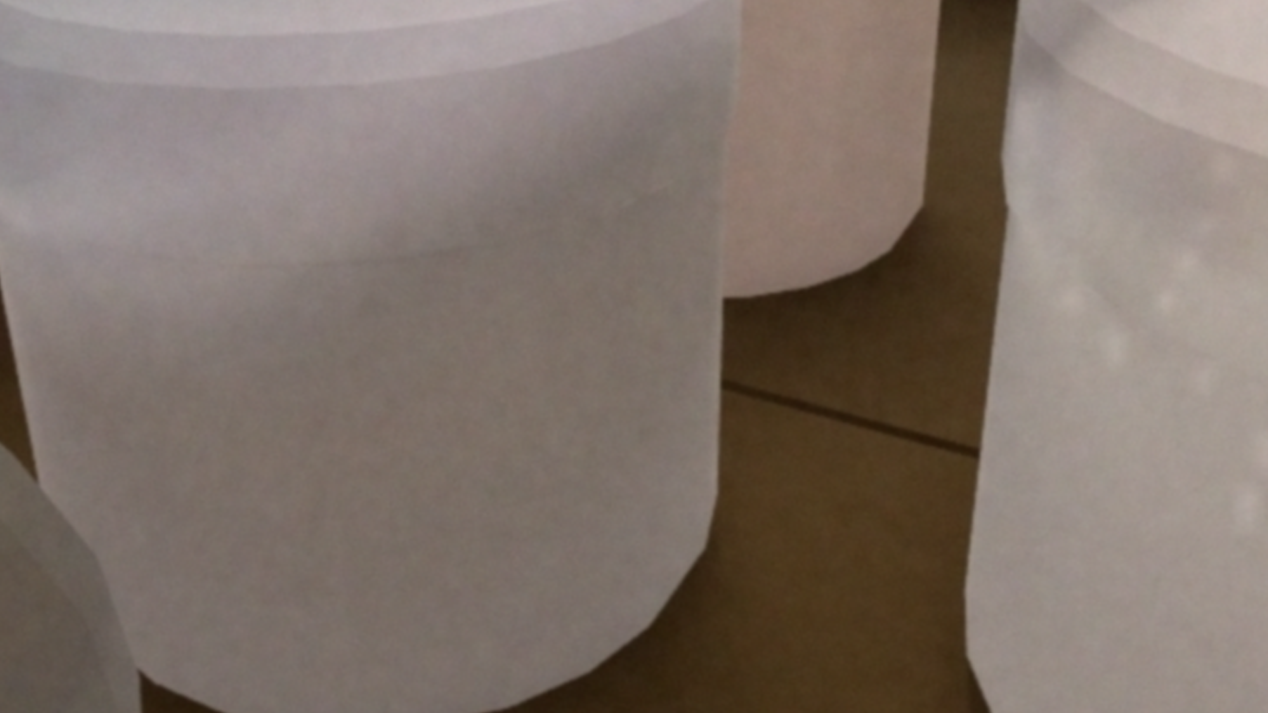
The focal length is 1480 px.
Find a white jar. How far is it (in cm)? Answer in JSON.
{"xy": [204, 471], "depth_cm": 12.3}
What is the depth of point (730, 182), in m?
0.198
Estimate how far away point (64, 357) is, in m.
0.127
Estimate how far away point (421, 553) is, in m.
0.124
